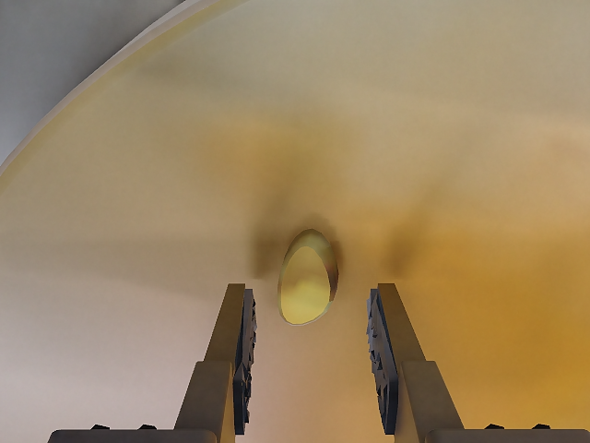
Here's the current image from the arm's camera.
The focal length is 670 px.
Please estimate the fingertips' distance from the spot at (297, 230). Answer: Roughly 2.2 centimetres
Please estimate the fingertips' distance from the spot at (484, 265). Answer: Roughly 5.1 centimetres
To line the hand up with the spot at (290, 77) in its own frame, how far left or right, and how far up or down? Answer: Left 0.5 centimetres, up 5.9 centimetres
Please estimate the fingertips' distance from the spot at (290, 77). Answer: Roughly 6.1 centimetres
